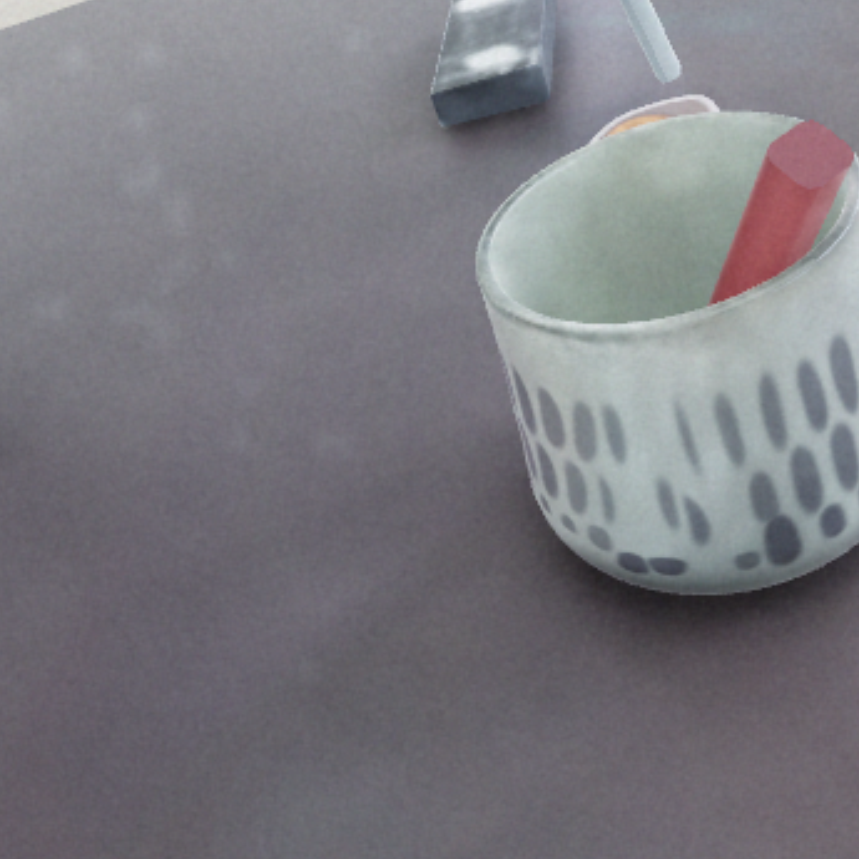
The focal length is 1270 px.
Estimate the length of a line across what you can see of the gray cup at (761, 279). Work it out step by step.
Actual size: about 12.3 cm
Endpoints: (718, 112), (835, 557)
Apparent size = sqrt((835 - 718)^2 + (557 - 112)^2) = 460 px
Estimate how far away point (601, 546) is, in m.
0.329
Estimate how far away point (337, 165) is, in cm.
60.1
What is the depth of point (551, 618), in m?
0.346
